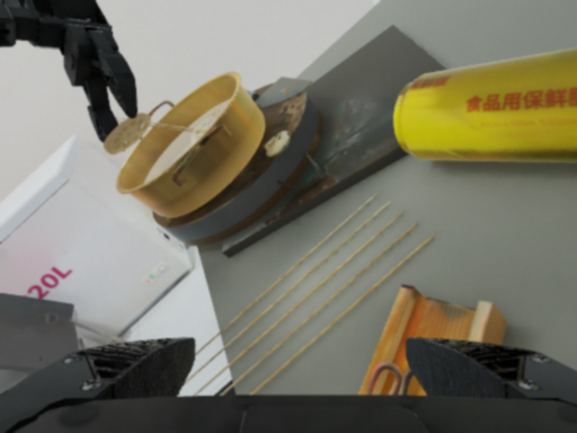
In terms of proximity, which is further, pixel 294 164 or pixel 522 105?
pixel 294 164

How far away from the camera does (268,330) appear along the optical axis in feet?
1.579

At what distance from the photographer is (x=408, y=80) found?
0.621m

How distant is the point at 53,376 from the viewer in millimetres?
98

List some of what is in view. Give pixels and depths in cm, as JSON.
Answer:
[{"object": "yellow cling film roll", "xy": [516, 109], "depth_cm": 34.6}, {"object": "round brown stand", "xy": [284, 168], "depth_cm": 60.7}, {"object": "scissors", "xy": [399, 386], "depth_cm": 30.4}, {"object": "gold cooking pot", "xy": [236, 131], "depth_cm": 61.0}]

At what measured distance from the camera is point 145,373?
0.368 feet

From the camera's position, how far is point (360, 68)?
0.756m

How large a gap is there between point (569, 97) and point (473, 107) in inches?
3.14

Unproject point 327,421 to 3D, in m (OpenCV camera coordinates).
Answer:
(0.005, 0.024, 0.043)

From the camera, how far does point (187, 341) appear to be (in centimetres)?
15.1

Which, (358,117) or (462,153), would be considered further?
(358,117)

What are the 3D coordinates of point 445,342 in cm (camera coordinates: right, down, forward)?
(5.8, 4.7, 13.7)

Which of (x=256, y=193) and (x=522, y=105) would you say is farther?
(x=256, y=193)

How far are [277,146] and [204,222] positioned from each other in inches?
7.00

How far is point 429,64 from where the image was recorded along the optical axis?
0.613m

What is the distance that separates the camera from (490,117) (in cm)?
36.5

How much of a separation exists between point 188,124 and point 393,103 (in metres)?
0.461

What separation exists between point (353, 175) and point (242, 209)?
0.613 feet
